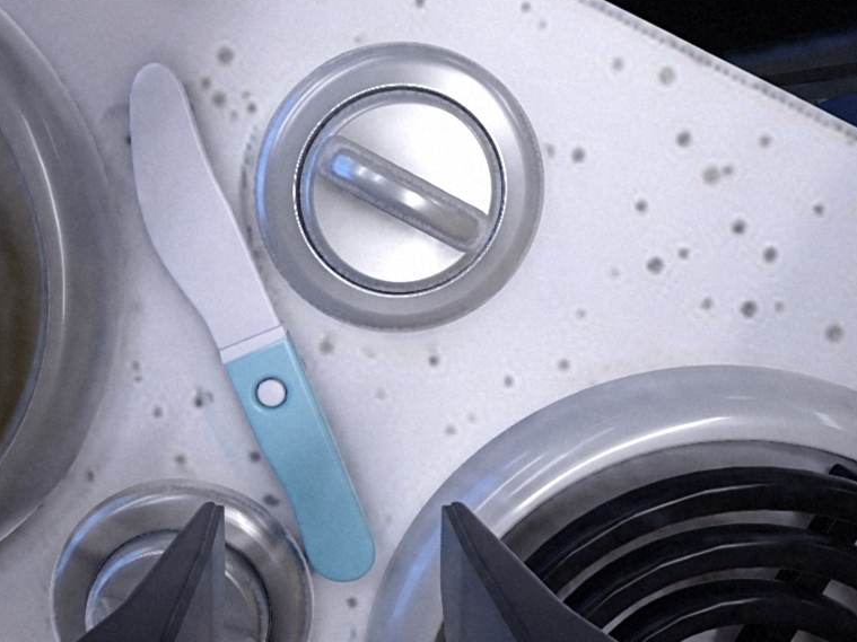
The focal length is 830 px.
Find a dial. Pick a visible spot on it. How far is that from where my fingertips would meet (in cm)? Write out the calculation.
Where the fingertips would meet: pixel (332, 547), depth ≈ 10.8 cm
Dial: pixel (372, 208), depth ≈ 15.0 cm
Forward = object depth - fingertip depth = 15.0 - 10.8 = 4.2 cm
Right of the fingertips ≈ 0.8 cm
Down from the fingertips ≈ -4.8 cm
Straight-line distance = √(forward² + right² + down²) = √(4.2² + 0.8² + (-4.8)²) = 6.4 cm
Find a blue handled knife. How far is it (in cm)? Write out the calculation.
Position in the image: (302, 448)
Edges: (132, 83), (348, 582)
Span in pixels = √((348 - 132)² + (582 - 83)²) = 544 px
Real span ≈ 10.6 cm
Depth = focal length × real span / span in pixels = 830 × 10.6 / 544 = 16.2 cm
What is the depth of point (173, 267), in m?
0.160
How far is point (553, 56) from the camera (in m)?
0.155
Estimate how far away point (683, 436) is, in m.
0.154
